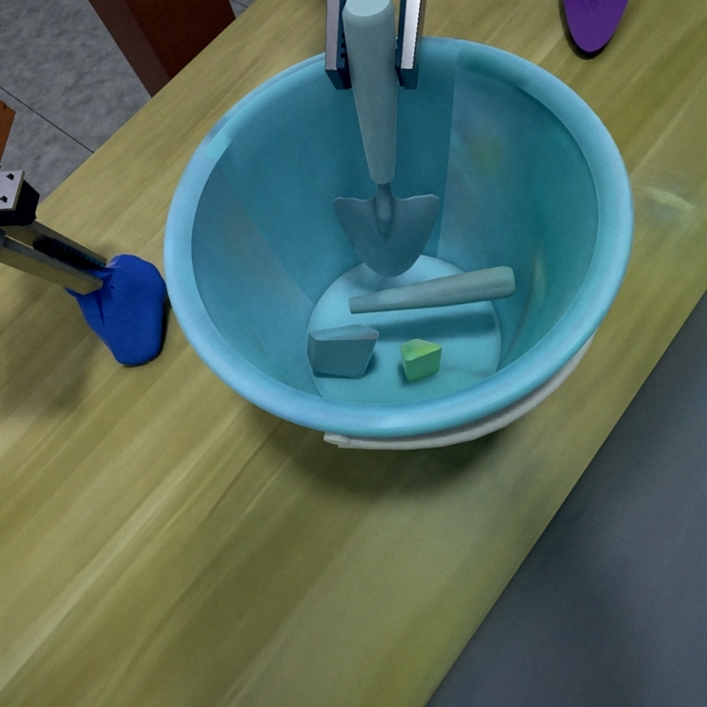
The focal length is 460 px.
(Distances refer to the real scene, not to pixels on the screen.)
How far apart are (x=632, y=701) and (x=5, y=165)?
6.954 feet

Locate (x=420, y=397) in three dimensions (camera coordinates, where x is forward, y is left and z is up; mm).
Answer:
(356, -52, -34)

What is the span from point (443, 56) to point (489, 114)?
0.128 feet

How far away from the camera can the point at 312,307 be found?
39.1 cm

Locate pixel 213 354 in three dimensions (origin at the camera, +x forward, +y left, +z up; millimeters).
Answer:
(201, 62, -1)

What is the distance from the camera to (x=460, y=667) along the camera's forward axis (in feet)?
0.909

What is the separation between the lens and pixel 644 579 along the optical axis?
0.153 meters

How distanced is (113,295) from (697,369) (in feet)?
1.316

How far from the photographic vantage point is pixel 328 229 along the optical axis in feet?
1.164

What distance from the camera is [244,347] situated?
0.253m

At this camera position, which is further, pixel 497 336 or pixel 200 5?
pixel 200 5

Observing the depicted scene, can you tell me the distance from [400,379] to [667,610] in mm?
244

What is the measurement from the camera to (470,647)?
0.942ft

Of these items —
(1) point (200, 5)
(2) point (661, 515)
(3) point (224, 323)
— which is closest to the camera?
(2) point (661, 515)

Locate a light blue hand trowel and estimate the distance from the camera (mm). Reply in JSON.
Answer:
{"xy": [373, 225], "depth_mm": 304}

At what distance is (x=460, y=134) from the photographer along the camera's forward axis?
0.917 ft

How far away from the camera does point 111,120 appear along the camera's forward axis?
1611 millimetres

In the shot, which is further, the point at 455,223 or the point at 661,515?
the point at 455,223
